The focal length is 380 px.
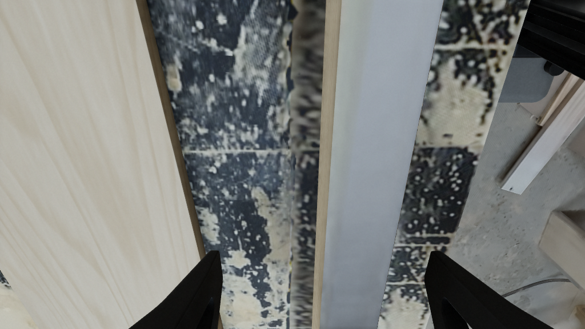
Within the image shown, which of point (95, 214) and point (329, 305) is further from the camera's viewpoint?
point (95, 214)

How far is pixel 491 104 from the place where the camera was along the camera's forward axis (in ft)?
0.892

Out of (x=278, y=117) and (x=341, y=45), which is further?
(x=278, y=117)

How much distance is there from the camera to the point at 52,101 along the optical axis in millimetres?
255

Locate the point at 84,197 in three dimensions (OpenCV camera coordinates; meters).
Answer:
(-0.165, 0.026, 0.298)

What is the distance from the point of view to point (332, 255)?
9.5cm

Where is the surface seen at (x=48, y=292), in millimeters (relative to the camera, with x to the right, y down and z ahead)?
(-233, 122, 360)

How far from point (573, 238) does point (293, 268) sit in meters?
1.460

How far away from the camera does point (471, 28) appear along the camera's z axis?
244 millimetres

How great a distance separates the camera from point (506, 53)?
0.252 metres

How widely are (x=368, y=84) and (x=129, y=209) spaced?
11.04 inches

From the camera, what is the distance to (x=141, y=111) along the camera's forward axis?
0.847 feet

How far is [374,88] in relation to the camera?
7.1 cm

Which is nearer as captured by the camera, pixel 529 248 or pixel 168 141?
pixel 168 141

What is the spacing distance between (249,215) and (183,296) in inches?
9.27

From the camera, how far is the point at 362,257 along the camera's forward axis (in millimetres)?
95

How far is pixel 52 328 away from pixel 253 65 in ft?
1.152
